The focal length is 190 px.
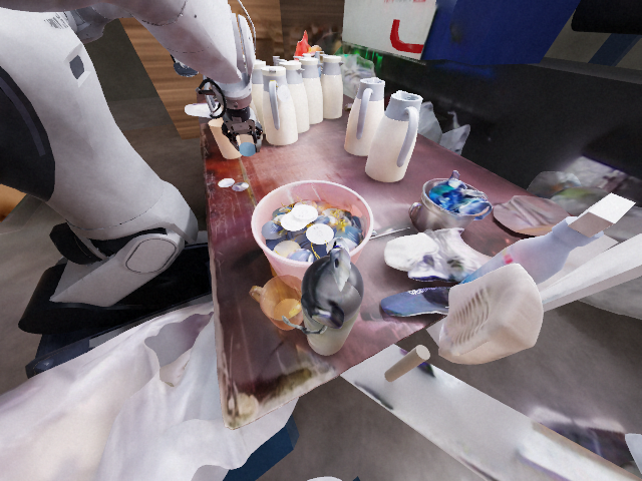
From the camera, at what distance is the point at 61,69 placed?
0.947ft

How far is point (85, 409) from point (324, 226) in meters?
0.583

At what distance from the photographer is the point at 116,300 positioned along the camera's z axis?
25.30 inches

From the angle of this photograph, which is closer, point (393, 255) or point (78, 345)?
point (393, 255)

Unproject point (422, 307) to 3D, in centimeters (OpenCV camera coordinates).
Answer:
(20.2, 13.2, 37.0)

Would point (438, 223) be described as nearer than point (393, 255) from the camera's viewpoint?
No

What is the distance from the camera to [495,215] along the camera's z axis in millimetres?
542

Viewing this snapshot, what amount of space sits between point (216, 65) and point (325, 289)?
1.149 feet

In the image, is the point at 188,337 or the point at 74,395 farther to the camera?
the point at 188,337

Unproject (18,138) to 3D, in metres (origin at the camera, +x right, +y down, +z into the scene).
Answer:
(-0.464, -0.156, 0.287)

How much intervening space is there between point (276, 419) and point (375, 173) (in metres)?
0.687

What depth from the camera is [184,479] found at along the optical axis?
0.847 feet

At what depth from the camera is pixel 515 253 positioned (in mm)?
280

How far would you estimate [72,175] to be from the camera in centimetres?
35.8

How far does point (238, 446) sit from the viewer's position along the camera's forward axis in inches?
11.39

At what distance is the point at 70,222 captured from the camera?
0.462 meters

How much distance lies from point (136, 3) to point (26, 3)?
0.240 ft
